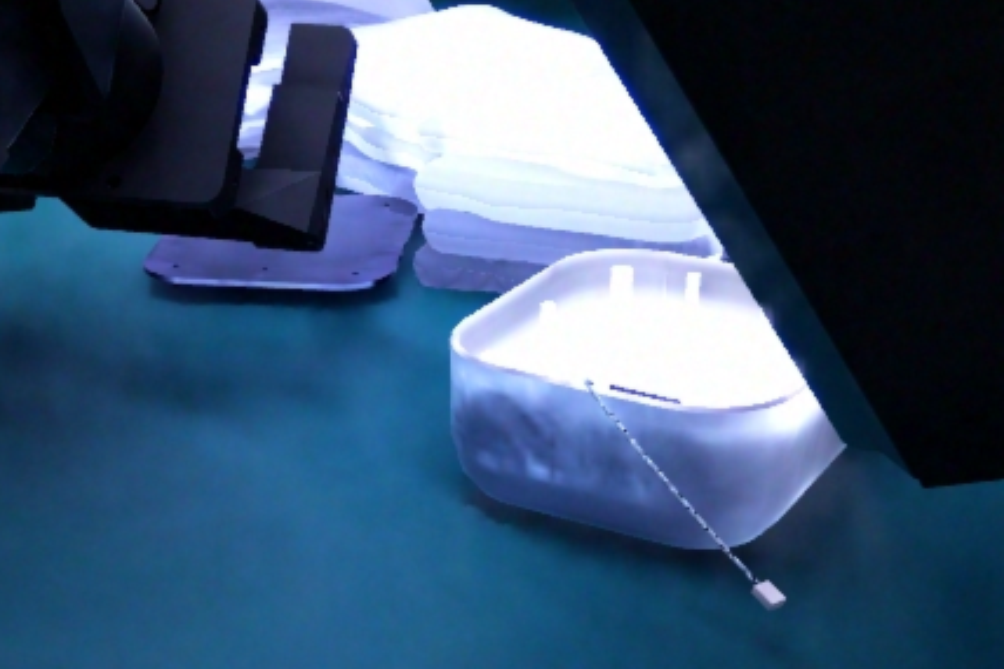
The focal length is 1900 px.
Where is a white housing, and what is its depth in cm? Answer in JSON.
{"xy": [594, 343], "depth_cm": 54.6}
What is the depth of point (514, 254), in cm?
61.6
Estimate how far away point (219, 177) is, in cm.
51.0
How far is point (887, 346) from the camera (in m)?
0.242
